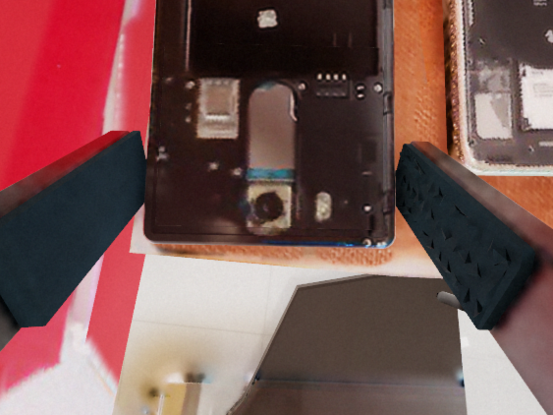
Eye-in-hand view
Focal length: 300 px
How far is the spot at (297, 88) from where the picture was taken?
9.4 centimetres or so.
From the camera, how far is the spot at (175, 69)?
Depth: 9.5 centimetres.
If I'm looking through this camera, how far away is the spot at (157, 141)?
9.4 centimetres, roughly.
Measure the spot at (297, 88) to the spot at (157, 141), straight line.
Around 4.6 centimetres, point to point.
Range to the spot at (182, 206)?
Estimated at 9.1 centimetres.
